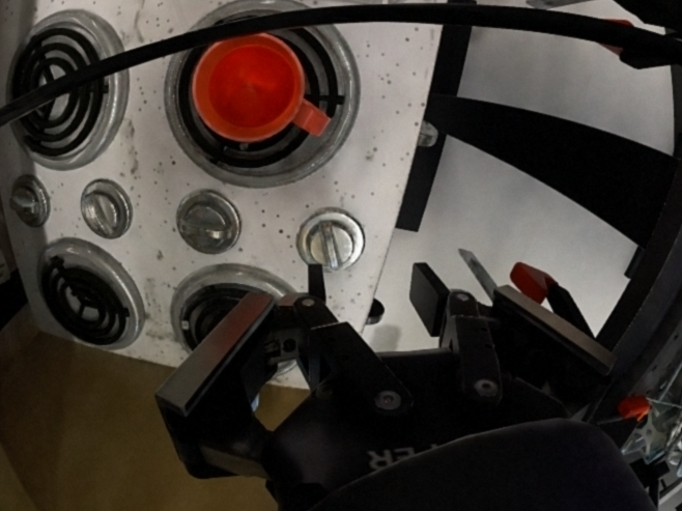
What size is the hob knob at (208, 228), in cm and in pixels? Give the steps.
Physical span ~ 3.5 cm
Endpoints: (191, 209), (222, 243)
Span in pixels = sqrt((222 - 191)**2 + (243 - 209)**2) = 46 px
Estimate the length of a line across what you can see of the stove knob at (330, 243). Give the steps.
Physical span ~ 3.5 cm
Endpoints: (312, 233), (351, 256)
Span in pixels = sqrt((351 - 312)**2 + (256 - 233)**2) = 45 px
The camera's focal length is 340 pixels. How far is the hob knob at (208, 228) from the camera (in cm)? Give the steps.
Depth = focal length * physical span / span in pixels = 340 * 3.5 / 46 = 25.9 cm
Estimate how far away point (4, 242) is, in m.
0.255
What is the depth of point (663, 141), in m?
0.663
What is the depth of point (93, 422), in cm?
25.5
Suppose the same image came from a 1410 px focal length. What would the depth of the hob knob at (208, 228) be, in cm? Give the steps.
Depth = focal length * physical span / span in pixels = 1410 * 3.5 / 46 = 107.3 cm
